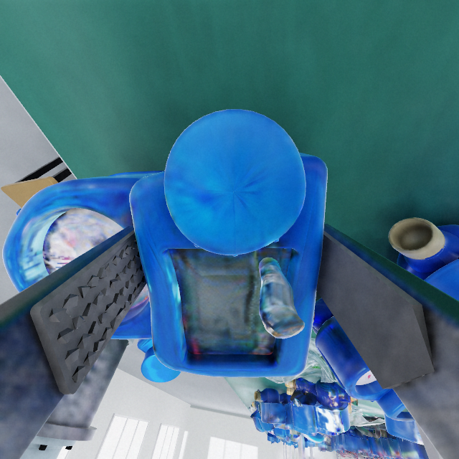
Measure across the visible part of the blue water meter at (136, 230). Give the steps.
Real size: about 12.7 cm
Endpoints: (16, 215), (321, 255)
Apparent size = sqrt((321 - 16)^2 + (255 - 215)^2) = 308 px
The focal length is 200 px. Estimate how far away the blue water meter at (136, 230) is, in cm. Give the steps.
Distance from the camera = focal length * real size / apparent size = 200 * 12.7 / 308 = 8.2 cm
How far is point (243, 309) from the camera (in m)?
0.092
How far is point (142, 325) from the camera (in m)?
0.105
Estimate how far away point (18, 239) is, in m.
0.091
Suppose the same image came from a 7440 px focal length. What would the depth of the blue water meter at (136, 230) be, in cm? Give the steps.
Distance from the camera = focal length * real size / apparent size = 7440 * 12.7 / 308 = 306.8 cm
